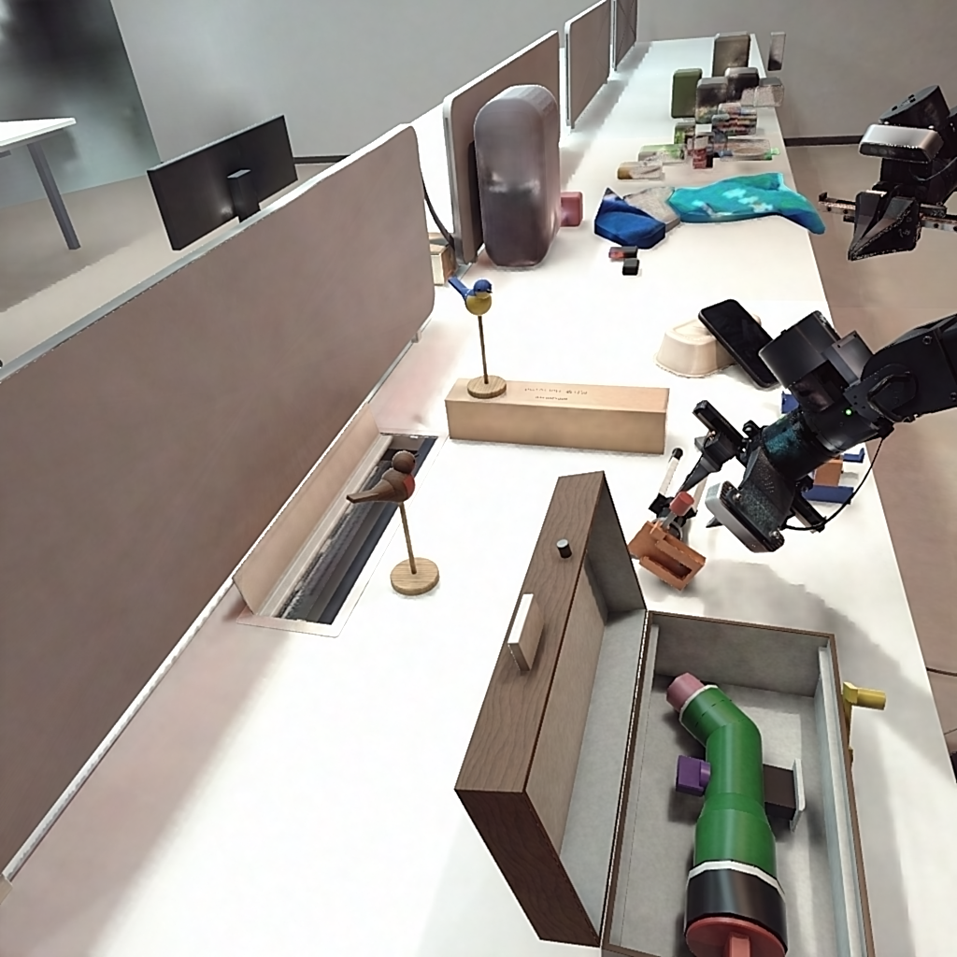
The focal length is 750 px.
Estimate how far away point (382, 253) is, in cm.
114.9
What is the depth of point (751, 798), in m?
0.534
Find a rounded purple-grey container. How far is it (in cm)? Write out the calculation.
Pixel: (504, 165)
Edges: (515, 86), (520, 267)
Apparent size = sqrt((520 - 515)^2 + (267 - 86)^2) = 181 px
True size: about 35.4 cm
Distance = focal length * true size / apparent size = 750 * 35.4 / 181 = 146.7 cm
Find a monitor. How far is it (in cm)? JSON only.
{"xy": [249, 154], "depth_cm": 172.2}
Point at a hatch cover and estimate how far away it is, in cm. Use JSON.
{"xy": [352, 461], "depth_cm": 101.5}
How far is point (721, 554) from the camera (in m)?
0.816
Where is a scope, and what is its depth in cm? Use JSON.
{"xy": [721, 855], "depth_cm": 49.4}
